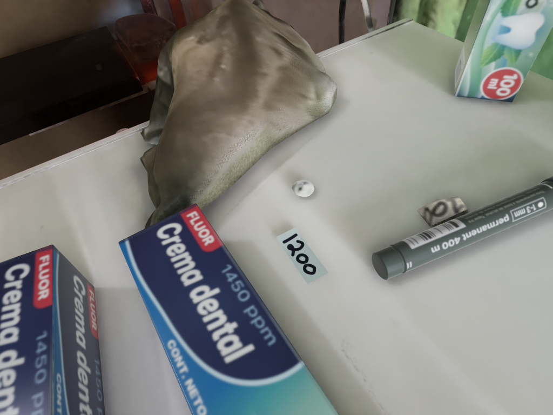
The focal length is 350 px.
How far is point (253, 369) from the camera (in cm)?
12.0
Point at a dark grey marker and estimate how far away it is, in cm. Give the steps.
Position in the image: (422, 252)
Edges: (460, 216), (471, 244)
Size in the image = √((471 - 460)² + (244 - 216)²) = 30 px
Physical size ≈ 1.4 cm
Distance = focal length · physical size / size in the image = 350 · 1.4 / 30 = 16.3 cm
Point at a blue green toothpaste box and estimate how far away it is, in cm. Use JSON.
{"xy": [202, 302], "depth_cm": 13.7}
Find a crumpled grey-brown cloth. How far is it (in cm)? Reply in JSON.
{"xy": [265, 70], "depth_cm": 21.8}
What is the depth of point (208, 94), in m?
0.203
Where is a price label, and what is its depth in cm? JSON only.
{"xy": [295, 244], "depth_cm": 19.0}
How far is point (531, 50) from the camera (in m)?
0.226
